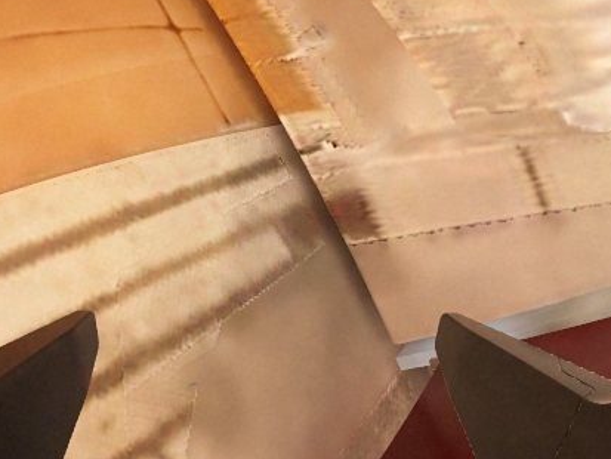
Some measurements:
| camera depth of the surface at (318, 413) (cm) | 39.6 |
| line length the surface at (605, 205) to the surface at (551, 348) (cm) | 13.1 |
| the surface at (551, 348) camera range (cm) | 35.3 |
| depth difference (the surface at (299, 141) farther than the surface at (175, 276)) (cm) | 11.7 |
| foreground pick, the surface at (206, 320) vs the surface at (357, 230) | surface at (206, 320) |
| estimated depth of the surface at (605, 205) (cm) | 30.6 |
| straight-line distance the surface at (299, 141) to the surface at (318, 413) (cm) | 26.7 |
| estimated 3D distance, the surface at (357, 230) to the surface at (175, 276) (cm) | 19.1 |
